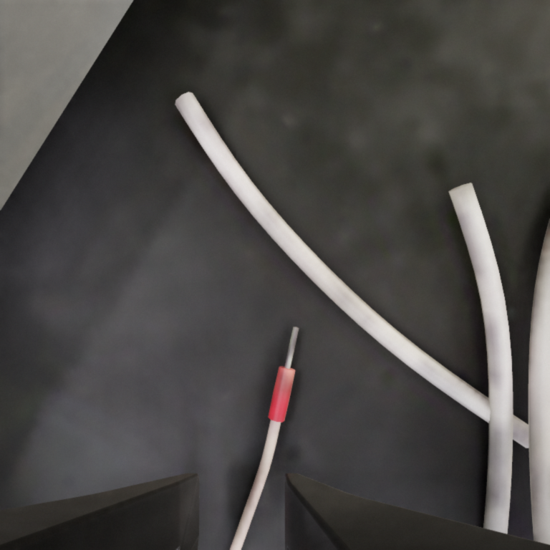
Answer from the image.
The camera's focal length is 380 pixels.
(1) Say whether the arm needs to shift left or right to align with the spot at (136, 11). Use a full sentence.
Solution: To bring the tool in line with the spot at (136, 11), nudge it left.
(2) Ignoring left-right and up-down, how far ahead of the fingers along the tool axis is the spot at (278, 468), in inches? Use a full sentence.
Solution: The remaining forward travel before the fingers are even with the spot at (278, 468) is 0.4 in.
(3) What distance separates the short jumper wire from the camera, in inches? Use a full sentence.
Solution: Seen from the camera, the short jumper wire lies at a depth of 3.3 in.
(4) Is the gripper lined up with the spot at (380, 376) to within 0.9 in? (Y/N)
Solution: N
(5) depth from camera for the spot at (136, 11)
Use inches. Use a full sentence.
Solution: From the lens, the spot at (136, 11) is about 3.5 in away.
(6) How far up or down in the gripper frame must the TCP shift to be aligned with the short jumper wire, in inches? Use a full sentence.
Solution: In the gripper's frame, the short jumper wire sits relative to its pointing line, up or down, at 0.6 in up.
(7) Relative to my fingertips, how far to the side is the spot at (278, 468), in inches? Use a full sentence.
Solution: Laterally, the spot at (278, 468) lies away from the gripper tips by 0.3 in right.
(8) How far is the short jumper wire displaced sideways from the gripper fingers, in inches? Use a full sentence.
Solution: Lining my fingers up with the short jumper wire takes a sideways move of 0.3 in right.
